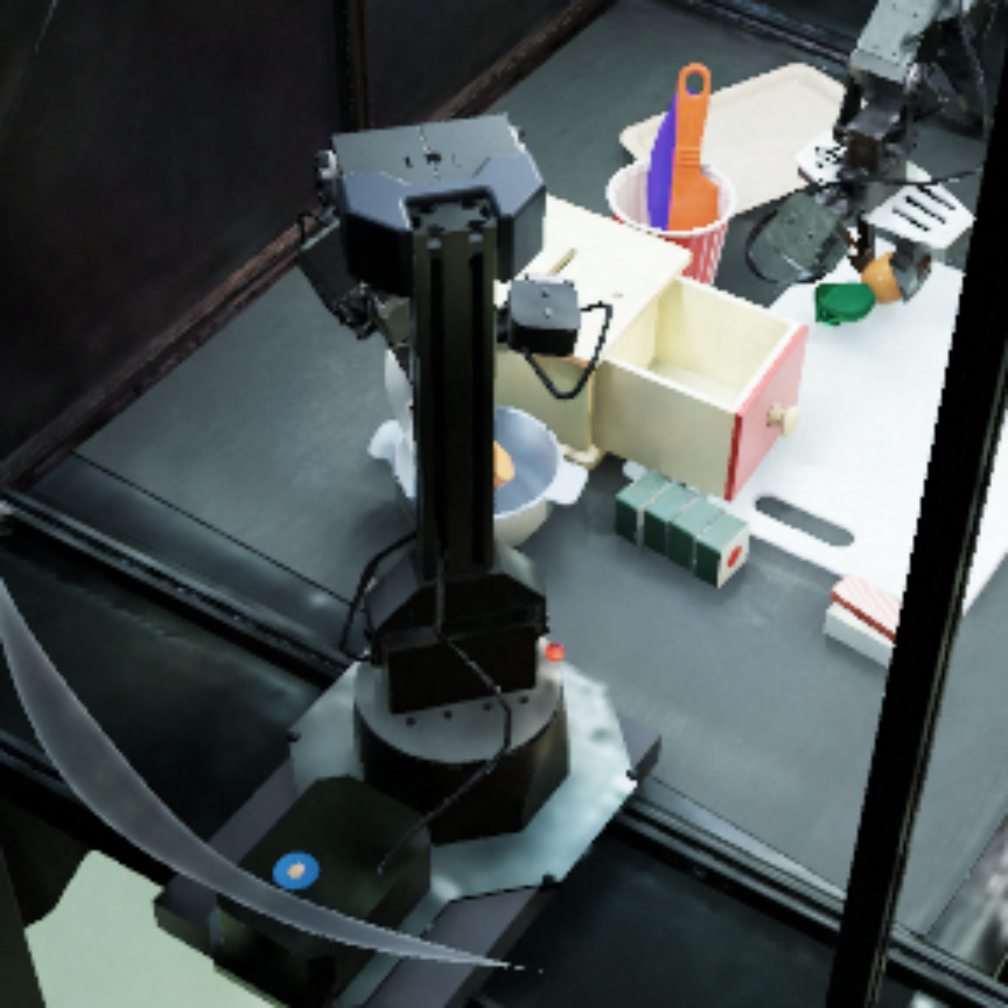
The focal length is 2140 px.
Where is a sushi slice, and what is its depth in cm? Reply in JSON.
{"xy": [719, 558], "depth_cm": 148.9}
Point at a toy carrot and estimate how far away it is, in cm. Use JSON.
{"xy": [841, 302], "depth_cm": 168.4}
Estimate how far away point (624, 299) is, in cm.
155.8
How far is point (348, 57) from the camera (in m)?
1.692
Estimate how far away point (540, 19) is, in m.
1.988
